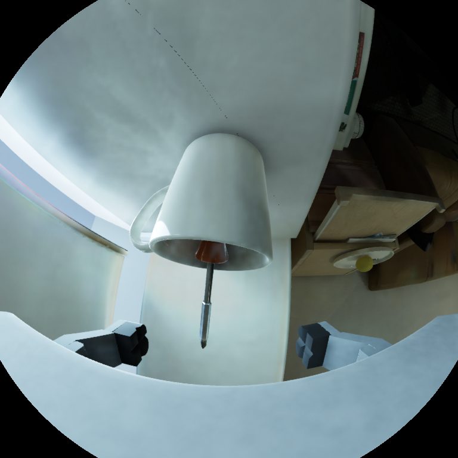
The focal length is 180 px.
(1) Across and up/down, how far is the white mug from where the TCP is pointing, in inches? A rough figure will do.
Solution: Slide 0 inches to the left and 3 inches up.
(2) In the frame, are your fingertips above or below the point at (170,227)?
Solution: In the frame, the fingertips are below the point at (170,227).
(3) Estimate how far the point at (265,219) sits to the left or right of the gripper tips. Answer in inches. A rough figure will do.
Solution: 1 inch to the right or so.
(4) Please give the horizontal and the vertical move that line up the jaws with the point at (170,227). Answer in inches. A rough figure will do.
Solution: Approximately 1 inch to the left and 2 inches up.
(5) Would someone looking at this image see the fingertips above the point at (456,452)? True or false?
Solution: True.
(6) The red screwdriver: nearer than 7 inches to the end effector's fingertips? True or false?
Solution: true
